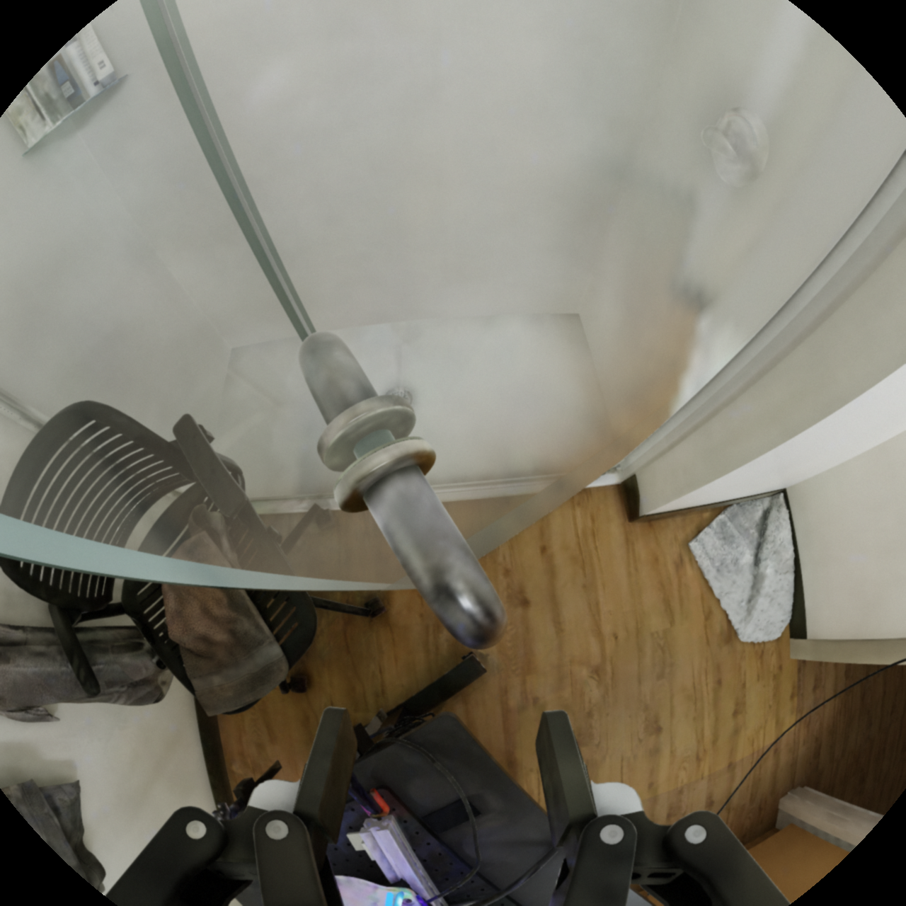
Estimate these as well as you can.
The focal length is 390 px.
From the end effector fingertips to the surface at 430,550 it is 5.7 cm.
The three-part move needed to put the fingertips on the surface at 480,628 is 0.9 cm right, 3.1 cm up and 1.0 cm forward.
Measured against the claw, the surface at 408,759 lies left.
Going by the hand-eye camera, the hand must shift toward the surface at 408,759 down.
